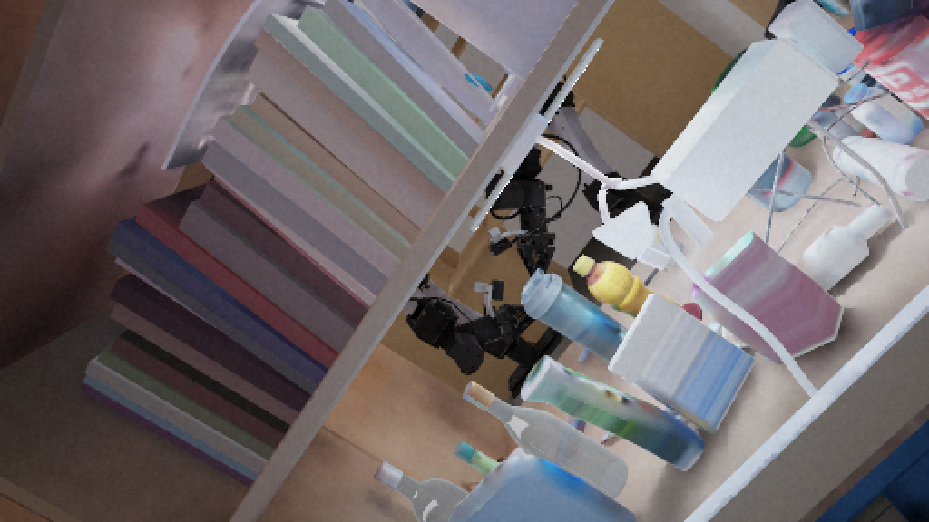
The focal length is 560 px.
How long do you think the white blue box @ [694, 381] is?
(A) 315 millimetres
(B) 1131 millimetres
(C) 597 millimetres
(D) 167 millimetres
Answer: (D) 167 millimetres
In the real world, how wide is the white blue box @ [694, 381]?
(A) 116 millimetres
(B) 464 millimetres
(C) 184 millimetres
(D) 292 millimetres
Answer: (A) 116 millimetres
distance camera the tall green container @ [683, 439]
(A) 1199 millimetres
(B) 734 millimetres
(C) 3197 millimetres
(D) 1958 millimetres
Answer: (B) 734 millimetres
How far from the camera would you say the book @ [153, 216] is?
(A) 644 millimetres
(B) 951 millimetres
(C) 295 millimetres
(D) 436 millimetres
Answer: (A) 644 millimetres
